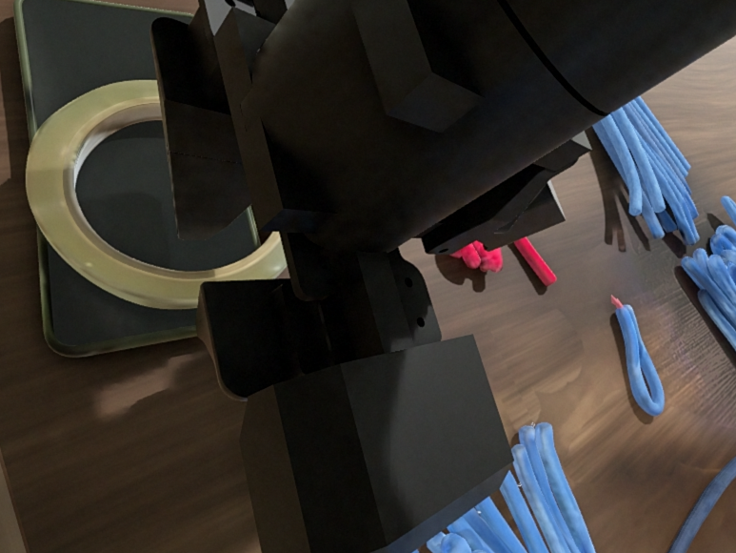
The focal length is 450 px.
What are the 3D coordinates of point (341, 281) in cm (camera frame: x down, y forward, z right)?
(0.1, 11.6, -0.5)

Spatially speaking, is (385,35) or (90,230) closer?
(385,35)

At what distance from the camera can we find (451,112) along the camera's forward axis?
71 millimetres

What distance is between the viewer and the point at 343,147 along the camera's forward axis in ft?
0.28

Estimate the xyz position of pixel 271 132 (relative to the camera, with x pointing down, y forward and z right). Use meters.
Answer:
(-0.029, 0.095, -0.018)

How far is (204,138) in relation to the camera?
5.67 inches

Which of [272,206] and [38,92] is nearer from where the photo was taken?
[272,206]

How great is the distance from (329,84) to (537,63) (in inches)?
1.42

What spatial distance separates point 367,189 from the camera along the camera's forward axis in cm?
9.1

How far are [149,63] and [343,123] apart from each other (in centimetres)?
19.3

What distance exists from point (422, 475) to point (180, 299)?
12.8 centimetres

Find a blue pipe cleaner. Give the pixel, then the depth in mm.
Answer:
(527, 481), 220 mm

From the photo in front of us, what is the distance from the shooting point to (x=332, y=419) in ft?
0.29

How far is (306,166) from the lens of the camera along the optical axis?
0.09m

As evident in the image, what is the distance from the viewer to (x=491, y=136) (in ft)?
0.25

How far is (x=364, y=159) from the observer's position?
86 mm

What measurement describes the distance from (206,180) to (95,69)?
10.9cm

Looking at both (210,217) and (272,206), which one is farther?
(210,217)
